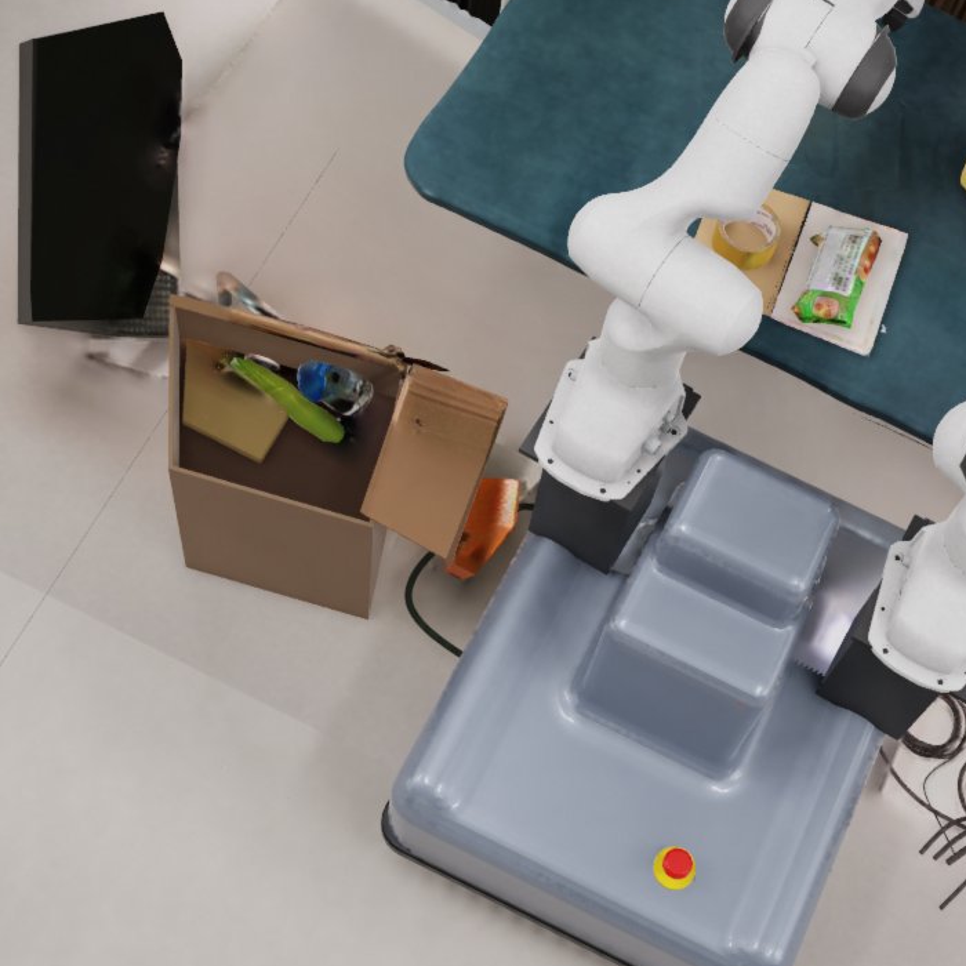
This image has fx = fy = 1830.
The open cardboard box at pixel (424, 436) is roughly 0.50 m across.
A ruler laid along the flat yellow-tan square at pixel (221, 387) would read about 0.18 m.
